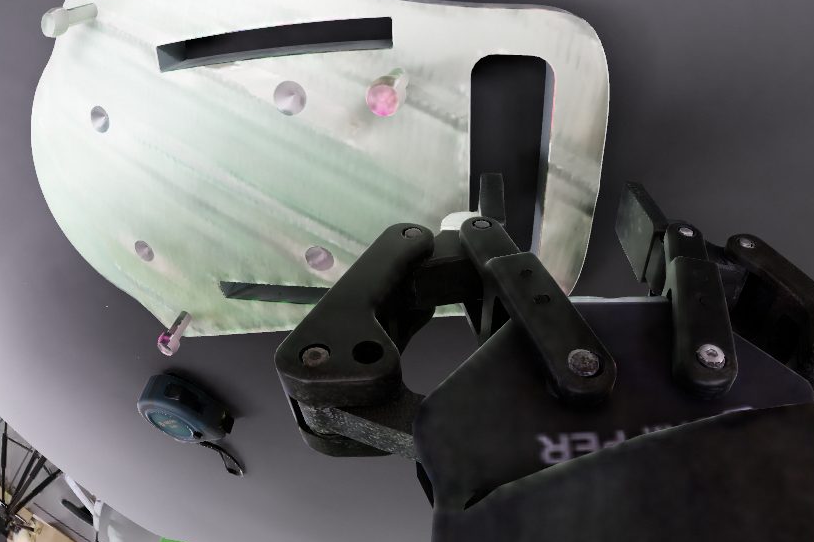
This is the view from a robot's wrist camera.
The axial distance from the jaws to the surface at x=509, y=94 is 0.016 m.
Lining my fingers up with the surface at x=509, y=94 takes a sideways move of 0.020 m to the left.
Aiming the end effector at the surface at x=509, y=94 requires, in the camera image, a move up.
